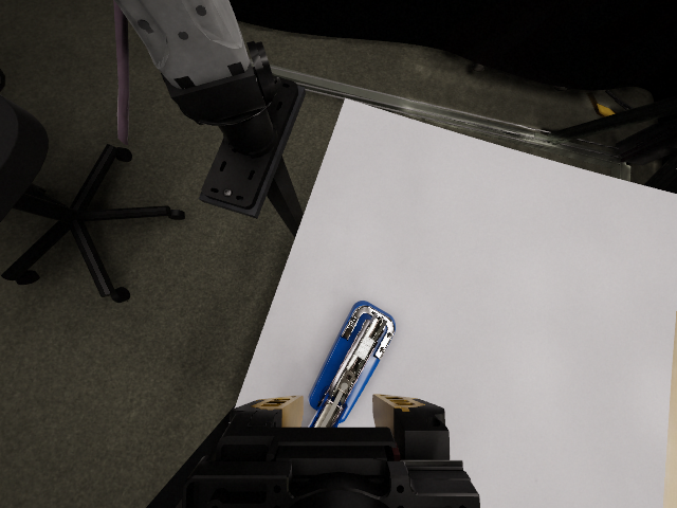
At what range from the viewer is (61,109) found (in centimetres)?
102.9

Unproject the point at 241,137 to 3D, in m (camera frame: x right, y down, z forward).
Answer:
(-0.115, -0.139, 0.272)

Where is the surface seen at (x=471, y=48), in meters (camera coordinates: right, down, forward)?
(0.616, -0.955, 1.066)

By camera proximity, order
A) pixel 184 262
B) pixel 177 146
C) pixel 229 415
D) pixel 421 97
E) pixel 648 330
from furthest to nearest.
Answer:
pixel 421 97, pixel 177 146, pixel 184 262, pixel 229 415, pixel 648 330

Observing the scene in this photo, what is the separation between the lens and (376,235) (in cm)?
30.6

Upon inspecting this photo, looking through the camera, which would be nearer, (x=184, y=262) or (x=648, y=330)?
(x=648, y=330)

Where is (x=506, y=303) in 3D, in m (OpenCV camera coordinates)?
(0.217, 0.064, 0.297)

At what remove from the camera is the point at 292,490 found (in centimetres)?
7.6

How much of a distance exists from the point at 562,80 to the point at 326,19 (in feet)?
3.712

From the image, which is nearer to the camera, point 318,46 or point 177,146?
point 177,146

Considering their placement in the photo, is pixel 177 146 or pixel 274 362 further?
pixel 177 146

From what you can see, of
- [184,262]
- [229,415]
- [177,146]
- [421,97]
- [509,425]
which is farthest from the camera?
[421,97]

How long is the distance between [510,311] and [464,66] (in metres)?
1.366

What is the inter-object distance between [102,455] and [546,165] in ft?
4.887

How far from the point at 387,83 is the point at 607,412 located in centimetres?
130.9

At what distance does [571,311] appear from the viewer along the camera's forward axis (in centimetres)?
29.7

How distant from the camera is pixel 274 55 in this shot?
3.643 feet

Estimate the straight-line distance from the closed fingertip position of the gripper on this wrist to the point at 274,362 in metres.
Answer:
0.132

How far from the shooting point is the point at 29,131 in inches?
20.22

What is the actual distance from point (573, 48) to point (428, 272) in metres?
1.379

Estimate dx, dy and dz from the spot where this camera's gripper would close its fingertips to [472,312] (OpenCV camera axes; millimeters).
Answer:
(171, -38, 122)

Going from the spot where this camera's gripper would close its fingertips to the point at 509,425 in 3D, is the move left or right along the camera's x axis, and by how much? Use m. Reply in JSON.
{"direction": "right", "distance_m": 0.202}

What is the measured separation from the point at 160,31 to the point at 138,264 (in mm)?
1074

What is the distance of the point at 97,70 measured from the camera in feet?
3.503

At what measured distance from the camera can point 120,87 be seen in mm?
192

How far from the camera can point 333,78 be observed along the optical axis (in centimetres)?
109.8

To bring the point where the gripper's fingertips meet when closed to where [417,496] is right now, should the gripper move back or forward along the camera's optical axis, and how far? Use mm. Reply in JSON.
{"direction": "back", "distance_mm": 97}
